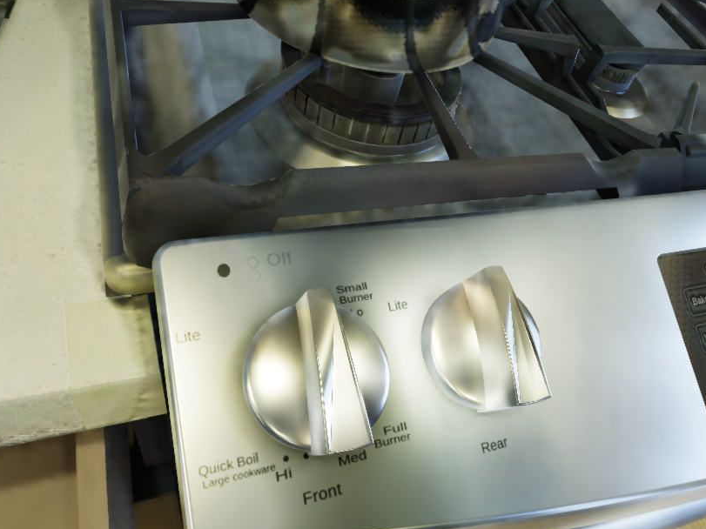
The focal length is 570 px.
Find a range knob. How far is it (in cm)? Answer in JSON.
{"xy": [505, 351], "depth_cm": 20.5}
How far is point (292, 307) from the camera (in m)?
0.20
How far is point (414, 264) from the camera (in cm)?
24.1
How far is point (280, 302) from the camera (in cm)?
21.7
